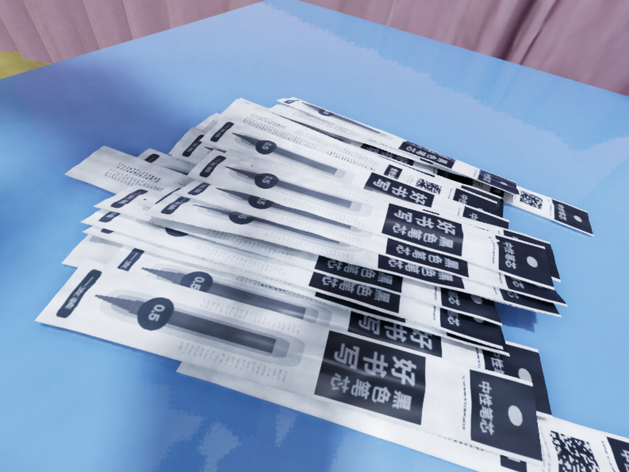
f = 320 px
the surface at 210,247 distance from viewpoint	14 cm
camera-nearest of the surface at 410,191 and the surface at 430,16	the surface at 410,191
spatial distance the surface at 210,247 to the surface at 430,16	113 cm
the surface at 127,239 depth beyond the surface at 438,439	3 cm
distance from camera to the surface at 470,329	12 cm
distance from camera to the surface at 325,285	13 cm
line length the surface at 127,239 to the surface at 325,285	8 cm
